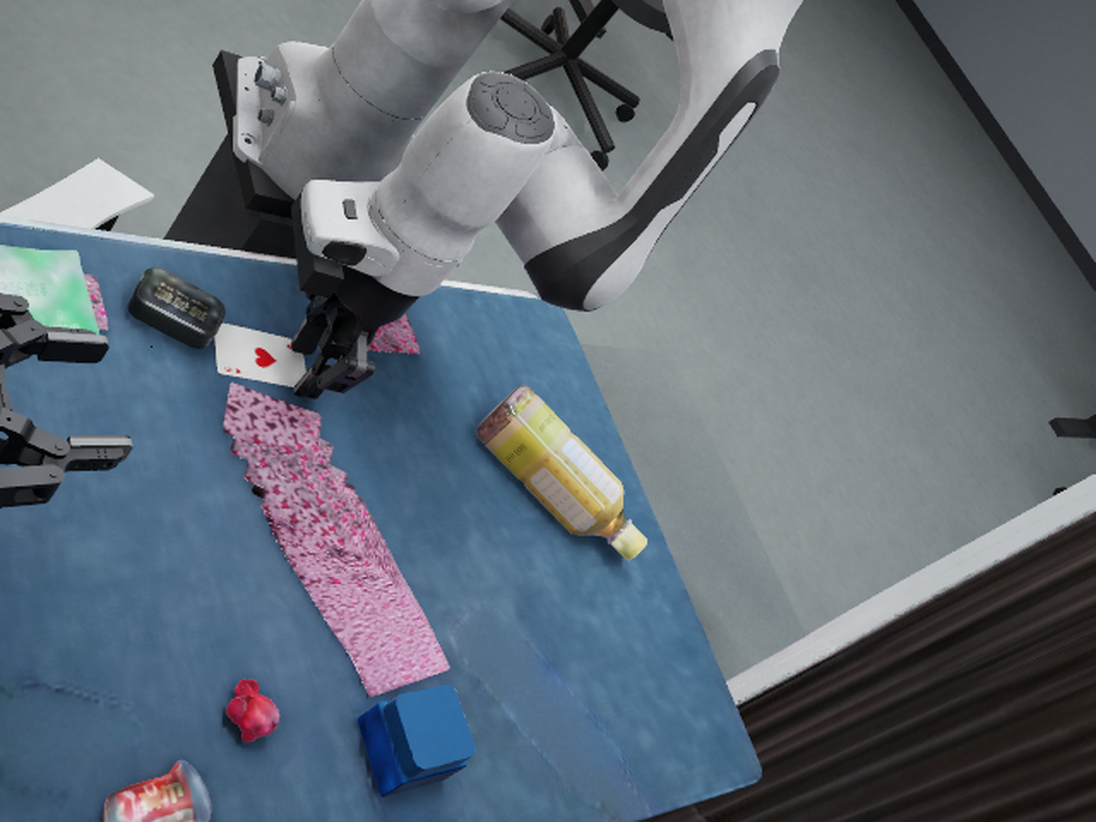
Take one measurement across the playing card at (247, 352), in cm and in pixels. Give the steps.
Real size ≈ 8.5 cm
Endpoints: (215, 347), (304, 363)
Apparent size = √((304 - 215)² + (363 - 347)²) = 90 px
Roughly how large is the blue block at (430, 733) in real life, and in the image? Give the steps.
Real size ≈ 7.8 cm
Endpoints: (368, 753), (467, 723)
Apparent size = √((467 - 368)² + (753 - 723)²) = 103 px
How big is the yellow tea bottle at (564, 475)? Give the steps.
Real size ≈ 18.1 cm
Endpoints: (497, 406), (621, 534)
Apparent size = √((621 - 497)² + (534 - 406)²) = 178 px
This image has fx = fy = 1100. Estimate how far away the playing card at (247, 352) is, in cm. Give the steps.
Distance = focal length × real size / apparent size = 1100 × 8.5 / 90 = 103.9 cm
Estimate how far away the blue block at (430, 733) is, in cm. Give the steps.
Distance = focal length × real size / apparent size = 1100 × 7.8 / 103 = 83.3 cm
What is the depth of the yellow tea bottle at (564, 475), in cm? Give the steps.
Distance = focal length × real size / apparent size = 1100 × 18.1 / 178 = 111.9 cm
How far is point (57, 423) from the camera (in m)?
0.828
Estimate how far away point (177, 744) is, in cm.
75.0
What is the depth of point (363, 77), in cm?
102.0
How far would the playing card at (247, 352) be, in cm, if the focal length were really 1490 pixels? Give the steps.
Distance = focal length × real size / apparent size = 1490 × 8.5 / 90 = 140.7 cm
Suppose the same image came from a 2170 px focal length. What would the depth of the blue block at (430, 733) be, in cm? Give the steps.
Distance = focal length × real size / apparent size = 2170 × 7.8 / 103 = 164.3 cm
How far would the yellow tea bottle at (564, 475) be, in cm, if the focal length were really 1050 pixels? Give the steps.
Distance = focal length × real size / apparent size = 1050 × 18.1 / 178 = 106.8 cm
